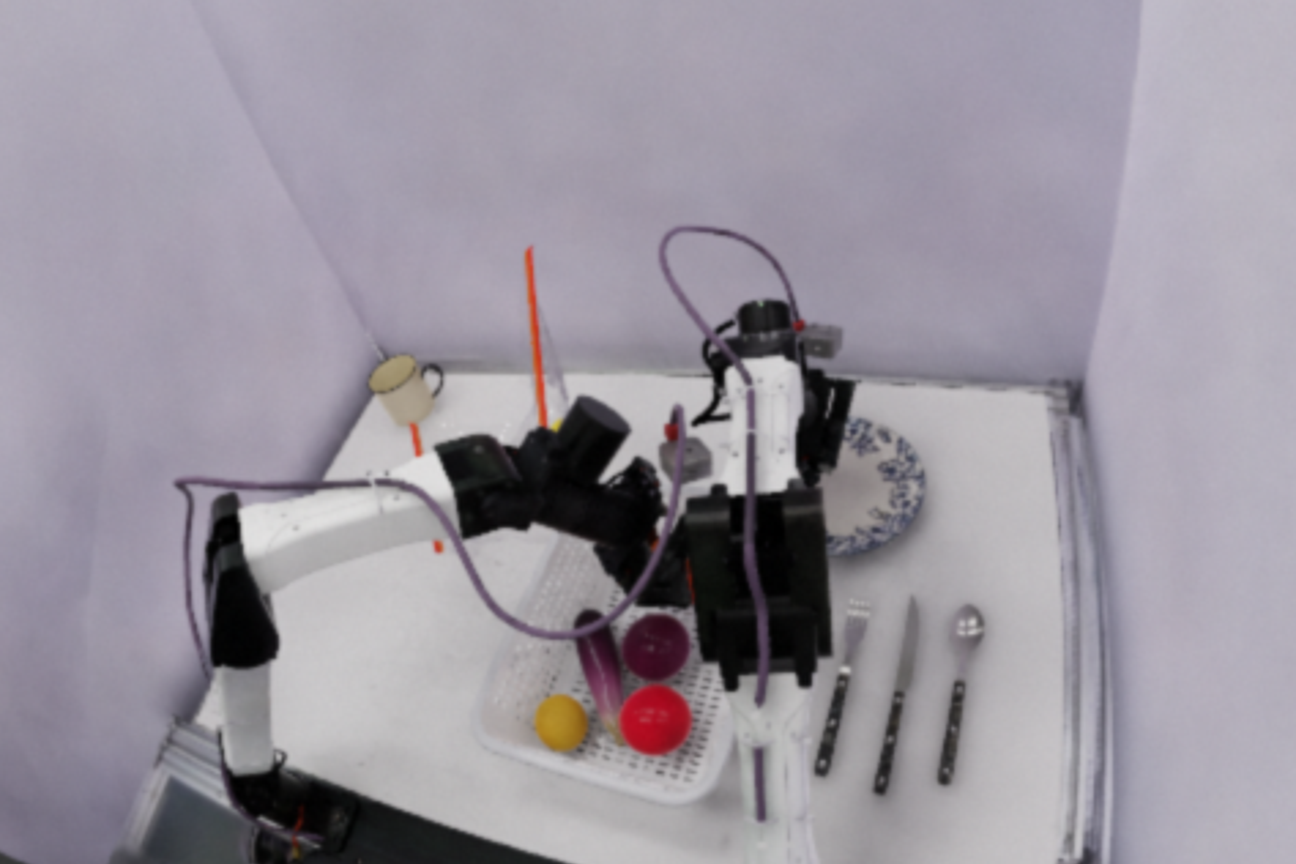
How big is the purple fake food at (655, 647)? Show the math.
Real size ≈ 7.4 cm
Edges: (631, 623), (680, 672)
Apparent size = √((680 - 631)² + (672 - 623)²) = 69 px
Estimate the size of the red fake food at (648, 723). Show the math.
Real size ≈ 7.3 cm
Edges: (624, 736), (688, 704)
Apparent size = √((688 - 624)² + (736 - 704)²) = 72 px
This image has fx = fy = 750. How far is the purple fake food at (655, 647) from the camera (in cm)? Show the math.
Distance = focal length × real size / apparent size = 750 × 7.4 / 69 = 80.4 cm
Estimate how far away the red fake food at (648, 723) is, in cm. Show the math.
Distance = focal length × real size / apparent size = 750 × 7.3 / 72 = 76.0 cm
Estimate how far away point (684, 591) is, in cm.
76.0
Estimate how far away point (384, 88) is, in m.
0.87
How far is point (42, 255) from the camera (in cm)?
67.9
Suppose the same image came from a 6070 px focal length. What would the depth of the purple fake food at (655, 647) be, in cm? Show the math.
Distance = focal length × real size / apparent size = 6070 × 7.4 / 69 = 651.0 cm
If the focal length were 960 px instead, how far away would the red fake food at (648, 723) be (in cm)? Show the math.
Distance = focal length × real size / apparent size = 960 × 7.3 / 72 = 97.3 cm
